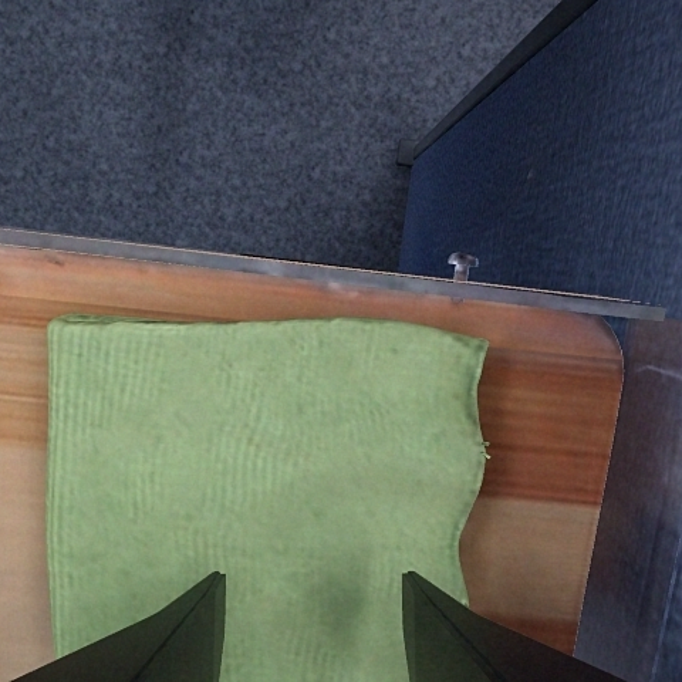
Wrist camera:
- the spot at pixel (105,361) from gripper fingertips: 2.7 inches
